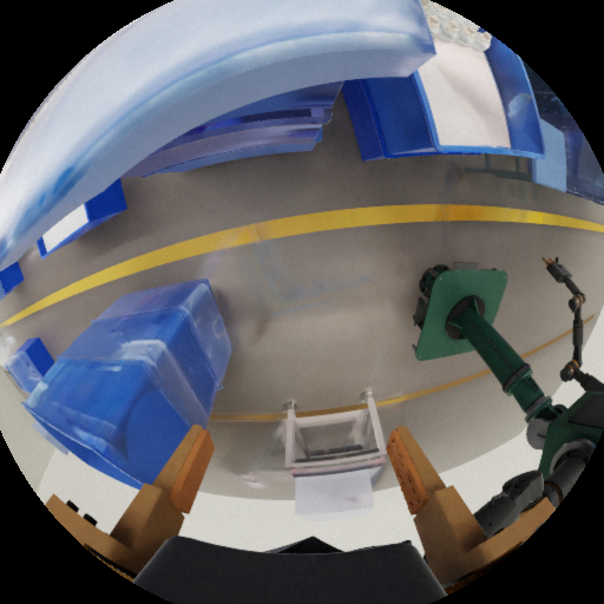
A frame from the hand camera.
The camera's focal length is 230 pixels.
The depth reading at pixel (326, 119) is 30.4 centimetres.
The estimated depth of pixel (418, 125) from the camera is 32.4 centimetres.
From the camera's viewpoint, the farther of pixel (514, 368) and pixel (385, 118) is pixel (514, 368).
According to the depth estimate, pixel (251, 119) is 50.2 centimetres from the camera.
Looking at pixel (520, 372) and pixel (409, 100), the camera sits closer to pixel (409, 100).
